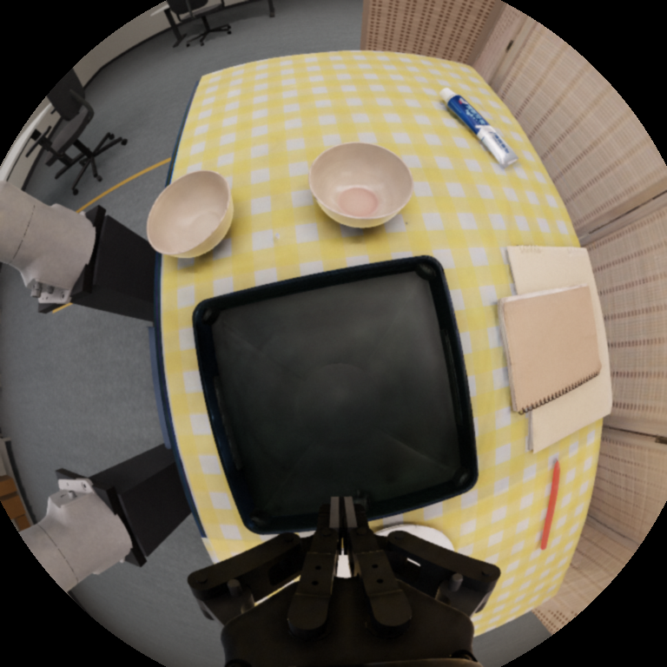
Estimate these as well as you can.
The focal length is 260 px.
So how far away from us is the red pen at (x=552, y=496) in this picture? 0.250 meters
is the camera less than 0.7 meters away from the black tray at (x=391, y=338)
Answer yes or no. Yes
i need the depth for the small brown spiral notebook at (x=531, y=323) 0.269 meters
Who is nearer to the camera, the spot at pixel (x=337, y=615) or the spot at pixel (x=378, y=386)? The spot at pixel (x=337, y=615)
